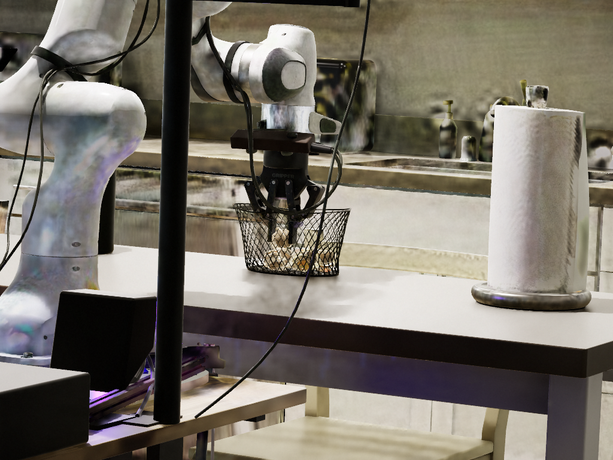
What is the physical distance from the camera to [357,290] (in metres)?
3.930

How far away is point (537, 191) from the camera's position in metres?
3.762

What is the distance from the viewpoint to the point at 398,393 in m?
3.658

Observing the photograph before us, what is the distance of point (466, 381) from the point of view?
360.6 centimetres

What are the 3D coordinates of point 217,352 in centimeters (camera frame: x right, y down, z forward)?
(-13.0, 17.9, 361.1)

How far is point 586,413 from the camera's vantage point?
3514 millimetres

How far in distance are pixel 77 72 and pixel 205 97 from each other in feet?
1.662

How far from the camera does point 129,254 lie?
4.313 metres

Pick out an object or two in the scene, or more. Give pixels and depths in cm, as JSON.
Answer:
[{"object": "black wire basket", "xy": [263, 271], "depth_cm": 412.3}, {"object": "silver paper towel holder", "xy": [503, 297], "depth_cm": 376.7}, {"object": "white paper towel roll", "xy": [548, 263], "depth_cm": 377.3}]

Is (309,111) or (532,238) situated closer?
(532,238)

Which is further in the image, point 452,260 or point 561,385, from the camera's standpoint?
point 452,260

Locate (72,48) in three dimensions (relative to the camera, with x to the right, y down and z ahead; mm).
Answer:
(-335, -260, 3529)

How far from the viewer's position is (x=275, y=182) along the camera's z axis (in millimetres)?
4087

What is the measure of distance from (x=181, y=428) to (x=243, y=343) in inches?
22.23

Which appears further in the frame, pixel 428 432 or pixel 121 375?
pixel 428 432

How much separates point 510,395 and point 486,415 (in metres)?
0.715

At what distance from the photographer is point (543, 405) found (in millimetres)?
3552

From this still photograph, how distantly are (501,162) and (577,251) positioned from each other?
182mm
